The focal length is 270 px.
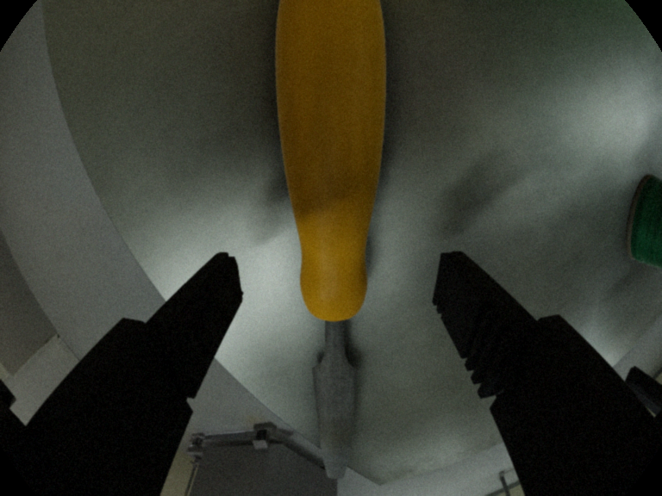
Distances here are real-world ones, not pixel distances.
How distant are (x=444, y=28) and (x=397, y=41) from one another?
1.9cm

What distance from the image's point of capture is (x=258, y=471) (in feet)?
3.687

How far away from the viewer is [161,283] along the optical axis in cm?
9.9

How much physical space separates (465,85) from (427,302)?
0.272ft

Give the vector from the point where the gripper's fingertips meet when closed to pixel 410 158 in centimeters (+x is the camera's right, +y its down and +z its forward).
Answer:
(2.3, -3.8, 0.8)

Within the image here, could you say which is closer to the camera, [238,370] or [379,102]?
[379,102]

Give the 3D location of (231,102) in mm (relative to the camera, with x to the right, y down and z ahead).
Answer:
(-32, -47, 73)

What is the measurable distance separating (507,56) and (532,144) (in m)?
0.035

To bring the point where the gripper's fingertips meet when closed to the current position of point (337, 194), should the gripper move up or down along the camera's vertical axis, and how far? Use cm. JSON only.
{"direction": "up", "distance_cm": 2.2}

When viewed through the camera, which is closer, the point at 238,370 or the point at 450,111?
the point at 450,111

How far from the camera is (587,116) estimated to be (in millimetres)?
68

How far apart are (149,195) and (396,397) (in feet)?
0.496

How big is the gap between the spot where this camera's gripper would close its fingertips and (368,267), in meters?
0.025

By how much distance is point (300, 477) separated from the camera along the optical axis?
4.323 ft

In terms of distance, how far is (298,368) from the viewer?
0.378ft

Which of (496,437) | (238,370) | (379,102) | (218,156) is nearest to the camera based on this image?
(379,102)

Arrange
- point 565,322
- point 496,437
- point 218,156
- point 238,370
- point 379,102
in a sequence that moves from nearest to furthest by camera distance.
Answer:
1. point 565,322
2. point 379,102
3. point 218,156
4. point 238,370
5. point 496,437

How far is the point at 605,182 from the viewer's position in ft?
0.256

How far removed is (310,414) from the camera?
0.429ft

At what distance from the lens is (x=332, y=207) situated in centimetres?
6.5

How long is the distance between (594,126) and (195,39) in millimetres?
168

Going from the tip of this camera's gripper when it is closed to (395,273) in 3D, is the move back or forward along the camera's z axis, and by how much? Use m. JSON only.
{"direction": "forward", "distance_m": 0.024}

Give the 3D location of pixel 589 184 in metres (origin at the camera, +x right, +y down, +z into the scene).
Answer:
(0.120, -0.030, 0.079)

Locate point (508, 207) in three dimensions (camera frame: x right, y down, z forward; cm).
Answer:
(6.8, -1.5, 8.5)

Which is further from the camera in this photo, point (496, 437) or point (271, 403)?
point (496, 437)

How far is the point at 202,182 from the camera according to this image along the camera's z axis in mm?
83

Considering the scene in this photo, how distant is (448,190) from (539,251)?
2.22 inches
